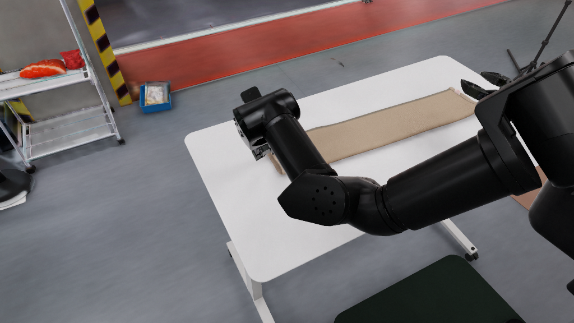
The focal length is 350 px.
Input: Please report the distance between the lens and pixel 68,18. Give it in centimeters. Tell me briefly.
Output: About 184 cm.
Input: What distance is there between the rack at 55,136 and the container at 167,92 (centimeters)? Answer in a sentence.
Output: It's about 78 cm.
Input: From this vantage point, how far off is the long brown towel at 398,128 (centimeters)? Tell me briefly.
Output: Estimated at 120 cm.
Input: Find the difference in distance from the camera, the rack at 55,136 versus pixel 345,131. Give it in centimeters. Tell me briefly.
Output: Estimated 108 cm.
Input: Can you tell me which is farther away, the snack bag at 78,62 or the blue bin at 150,109? Answer in a sentence.
Output: It would be the blue bin.
Input: what is distance of the container at 167,92 to the camera
Give it in centimeters. Tell me briefly.
Output: Roughly 262 cm.
